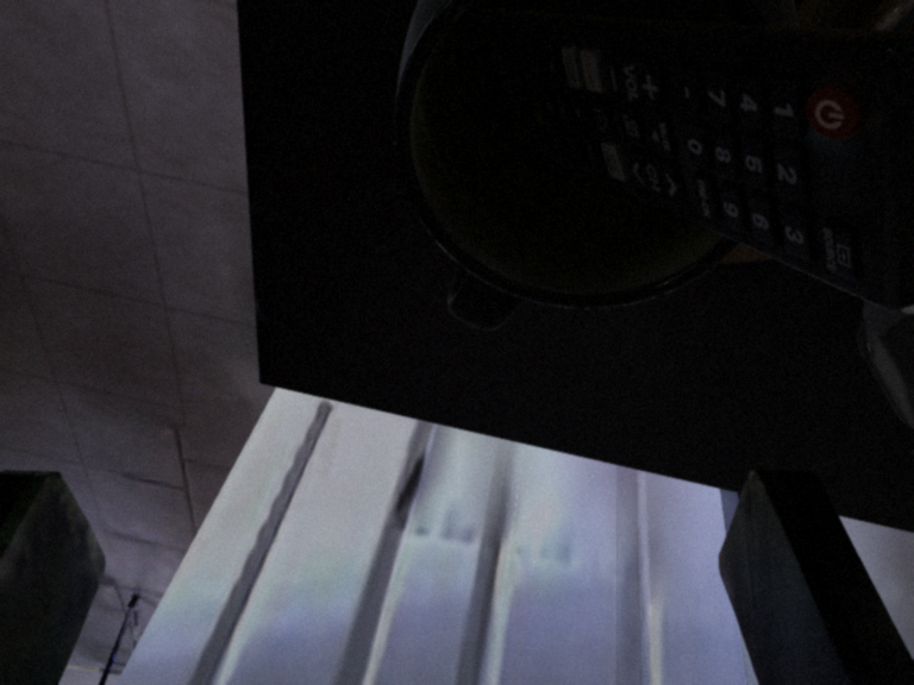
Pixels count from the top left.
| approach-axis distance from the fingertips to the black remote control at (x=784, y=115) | 4.1 cm |
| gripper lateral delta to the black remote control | right by 5.9 cm |
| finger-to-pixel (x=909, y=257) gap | 8.2 cm |
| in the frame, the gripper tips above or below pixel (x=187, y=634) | above |
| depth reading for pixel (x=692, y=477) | 39.5 cm |
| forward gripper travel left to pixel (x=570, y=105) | 11.4 cm |
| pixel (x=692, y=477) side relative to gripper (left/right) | right |
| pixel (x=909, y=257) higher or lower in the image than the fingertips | higher |
